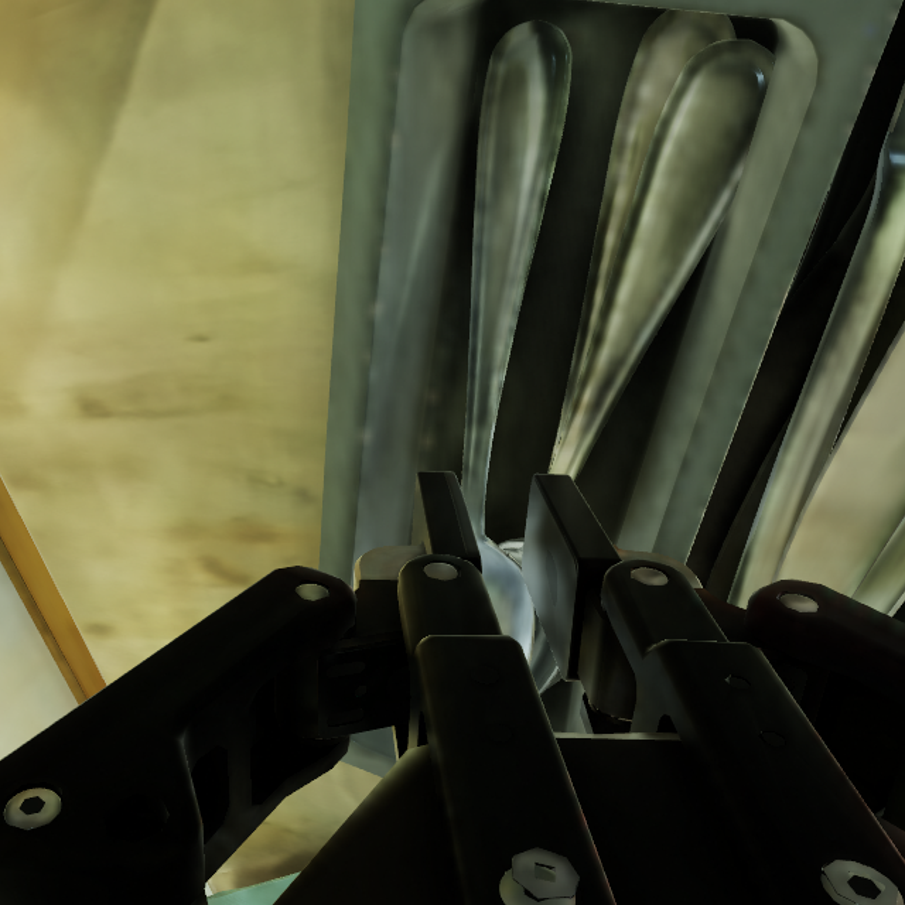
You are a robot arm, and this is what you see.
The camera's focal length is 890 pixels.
Determine the axial distance between the fingertips and the teaspoon at 535,126. Answer in centimeters. Number only.

3.0

For the teaspoon at 535,126, what's the left/right correction for the gripper in centimeters? Number only. Positive means left.

-0.8

Determine the lateral and vertical displacement of the end effector required to align it with the spot at pixel 519,523 in the gripper's frame. Answer in centimeters. Number only. Positive means left and up.

[-1.8, -2.7]

